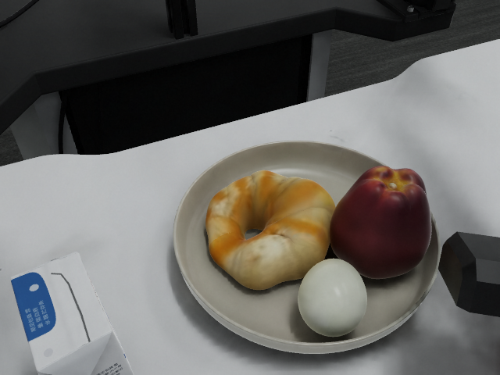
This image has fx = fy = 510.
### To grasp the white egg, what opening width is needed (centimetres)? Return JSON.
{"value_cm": 4.7}

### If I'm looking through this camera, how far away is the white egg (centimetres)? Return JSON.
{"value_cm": 33.9}

